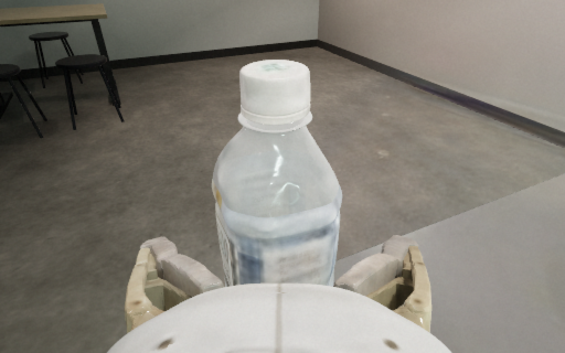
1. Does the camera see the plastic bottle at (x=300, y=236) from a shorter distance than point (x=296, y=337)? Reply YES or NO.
NO
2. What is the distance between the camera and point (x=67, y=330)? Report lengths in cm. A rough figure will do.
121 cm
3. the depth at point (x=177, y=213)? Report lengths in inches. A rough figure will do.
69 in
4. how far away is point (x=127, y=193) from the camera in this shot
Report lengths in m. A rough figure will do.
1.91 m
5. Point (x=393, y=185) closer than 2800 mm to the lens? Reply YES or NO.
YES
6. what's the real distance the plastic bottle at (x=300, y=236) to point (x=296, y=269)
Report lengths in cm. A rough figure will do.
2 cm
